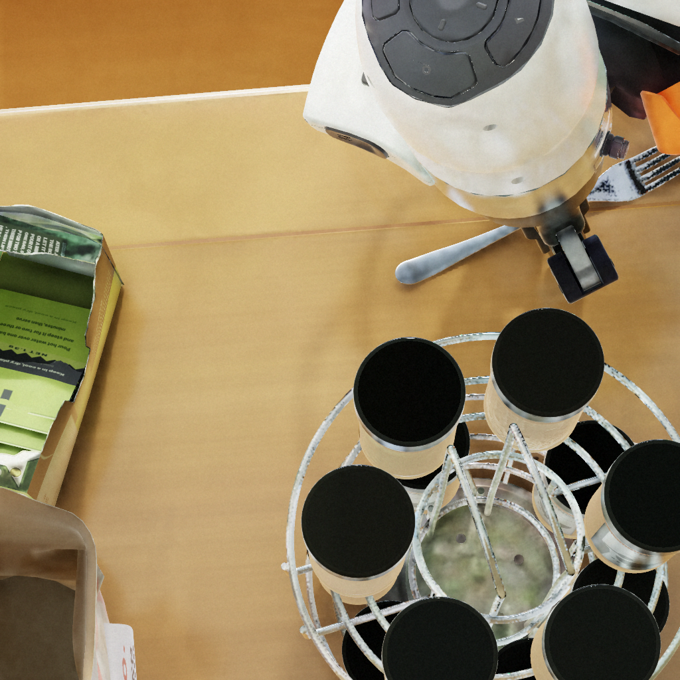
Range to the silver fork @ <626, 189> (centimetres)? Answer: 100.6 cm
Calculate the distance from the surface at <440, 432> to the silver fork @ <626, 189>. [centimetres] Answer: 31.2 cm
So how far is the surface at <127, 529> from the silver wire spice rack @ <516, 568> (centimetres)? Answer: 20.3 cm
From where this photo was taken, how far away is the silver wire spice rack @ <516, 568> (centimetres)? Answer: 95.1 cm
Depth reading at the surface at <336, 220> (centimetres)? Answer: 100.7 cm
What's the depth to the surface at <245, 544> (centimetres)? Answer: 96.8 cm
Estimate the distance from the camera to the surface at <208, 451>. [centimetres] Answer: 98.0 cm
